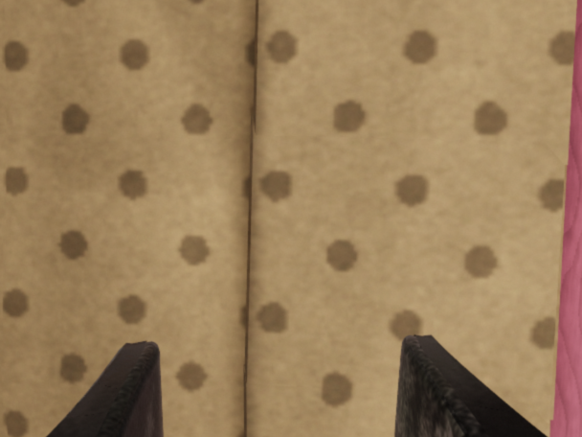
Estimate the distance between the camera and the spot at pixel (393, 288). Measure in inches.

8.3 inches.

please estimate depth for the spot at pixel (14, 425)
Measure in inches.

9.3 inches.

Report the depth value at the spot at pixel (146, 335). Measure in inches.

9.0 inches.

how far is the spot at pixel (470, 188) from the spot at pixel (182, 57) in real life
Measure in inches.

3.4 inches.

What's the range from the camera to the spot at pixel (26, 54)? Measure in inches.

9.0 inches.

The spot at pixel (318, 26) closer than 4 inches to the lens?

No.

